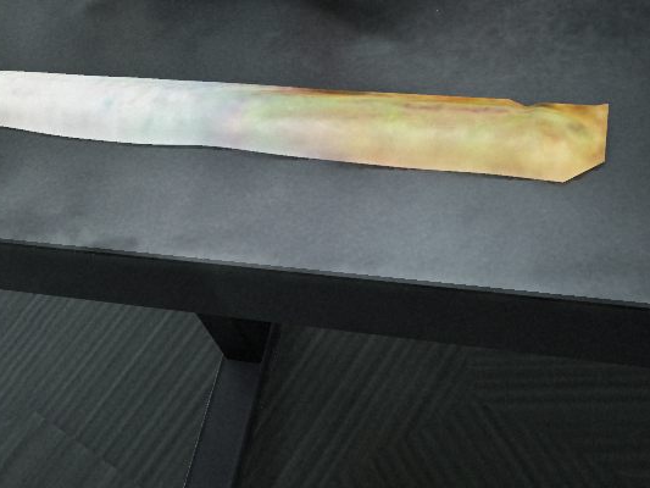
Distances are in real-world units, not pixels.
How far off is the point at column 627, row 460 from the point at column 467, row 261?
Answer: about 86.3 cm
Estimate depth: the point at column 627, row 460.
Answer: about 95.8 cm
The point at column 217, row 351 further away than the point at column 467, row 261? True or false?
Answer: true
